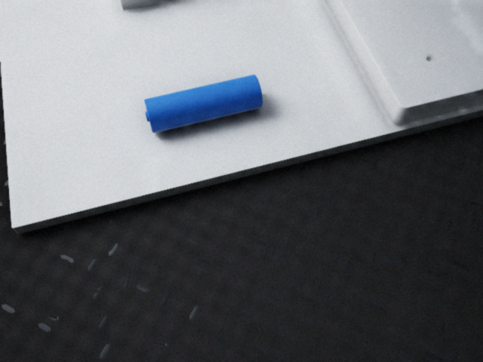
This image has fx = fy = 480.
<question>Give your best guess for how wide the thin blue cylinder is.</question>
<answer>about 0.015 m</answer>
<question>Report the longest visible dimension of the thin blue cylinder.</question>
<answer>about 0.050 m</answer>
